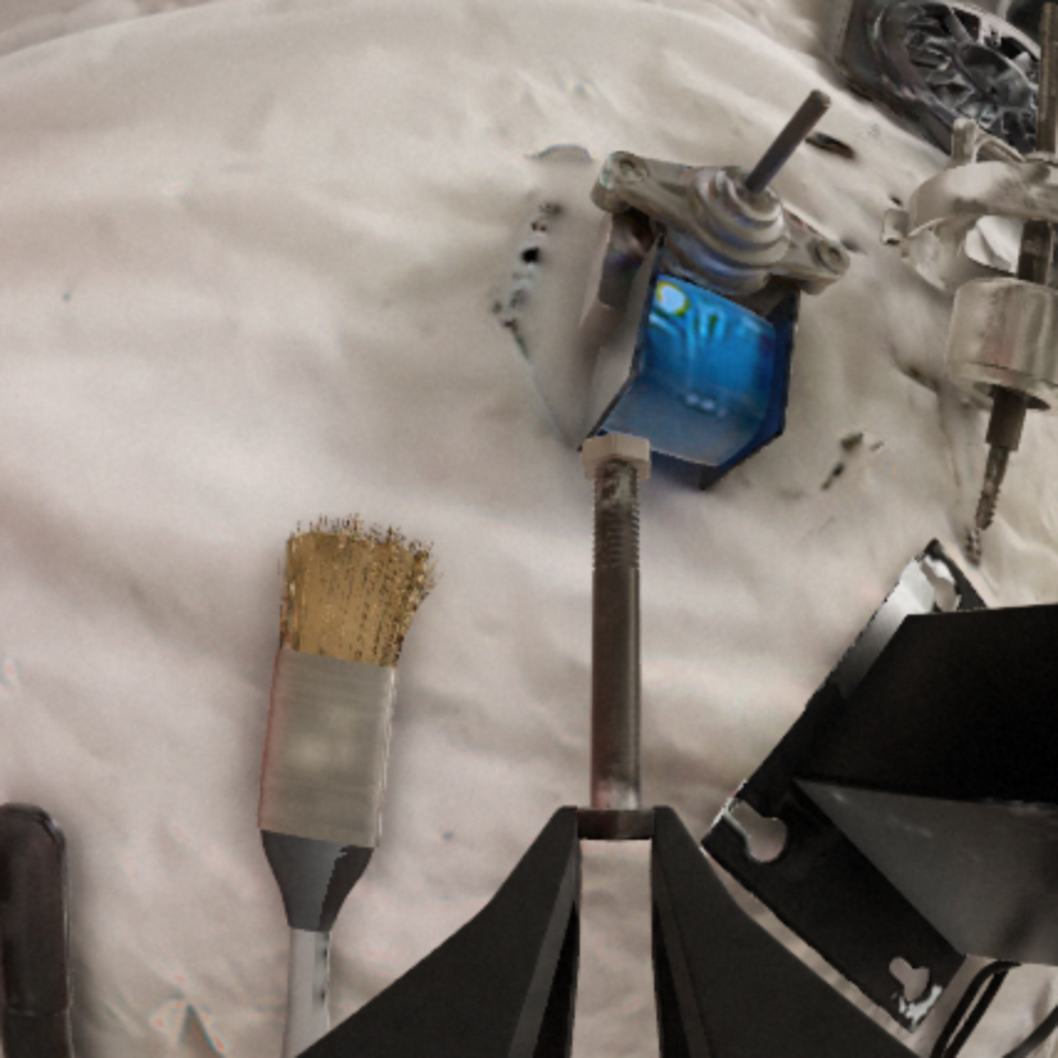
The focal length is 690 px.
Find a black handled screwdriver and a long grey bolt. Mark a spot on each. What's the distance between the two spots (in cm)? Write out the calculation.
Black handled screwdriver: at (38, 1014), depth ≈ 7.7 cm
Long grey bolt: at (618, 816), depth ≈ 9.4 cm
Gap across the image ≈ 12.3 cm
Depth gap = 9.4 - 7.7 = 1.7 cm
Straight-line distance = sqrt(gap across the image^2 + depth gap^2) = sqrt(12.3^2 + 1.7^2) = 12.4 cm
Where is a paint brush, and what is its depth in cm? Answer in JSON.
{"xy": [320, 625], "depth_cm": 12.3}
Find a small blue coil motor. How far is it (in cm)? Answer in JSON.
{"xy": [662, 293], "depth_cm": 13.3}
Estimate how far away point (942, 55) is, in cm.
23.0
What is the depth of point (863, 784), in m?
0.13
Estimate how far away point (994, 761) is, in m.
0.11
